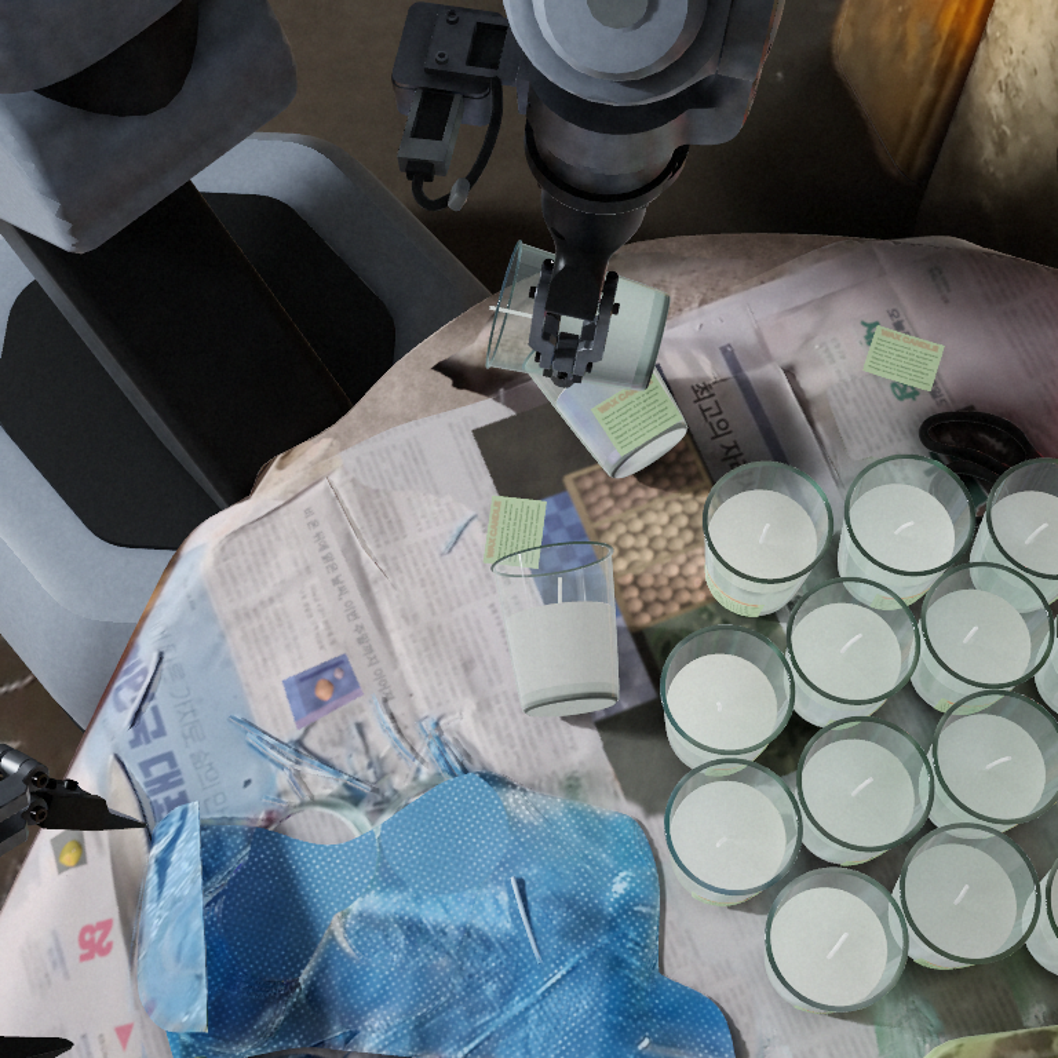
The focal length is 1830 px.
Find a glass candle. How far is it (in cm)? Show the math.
Position in the image: (562, 601)
Opposite edges: (551, 544), (558, 716)
Apparent span = sqrt((558 - 551)**2 + (716 - 544)**2) = 172 px
Real span ~ 9.6 cm
Distance = focal length * real span / apparent span = 1830 * 9.6 / 172 = 102.1 cm
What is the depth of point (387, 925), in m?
0.98
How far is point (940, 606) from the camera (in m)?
0.99
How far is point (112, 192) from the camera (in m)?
1.01
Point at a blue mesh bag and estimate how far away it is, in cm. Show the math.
Position in the image: (374, 925)
Opposite edges: (140, 914), (659, 914)
Apparent span = 659 - 140 = 519 px
Real span ~ 27.8 cm
Distance = focal length * real span / apparent span = 1830 * 27.8 / 519 = 98.0 cm
